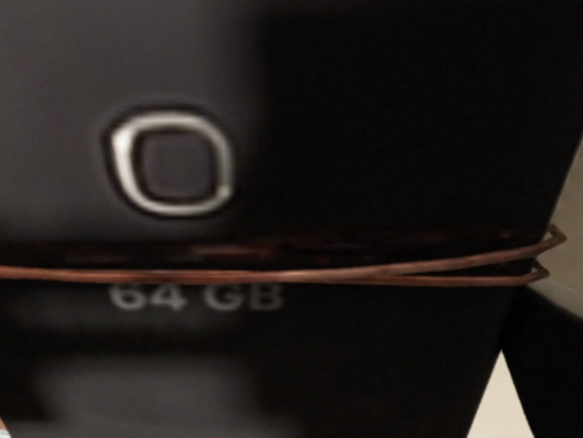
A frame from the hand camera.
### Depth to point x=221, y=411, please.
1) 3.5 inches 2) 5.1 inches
1)

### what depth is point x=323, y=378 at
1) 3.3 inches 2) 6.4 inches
1)

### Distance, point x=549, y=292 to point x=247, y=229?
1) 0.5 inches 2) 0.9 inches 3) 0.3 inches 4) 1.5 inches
4)

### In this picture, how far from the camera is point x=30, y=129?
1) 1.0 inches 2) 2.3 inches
2)

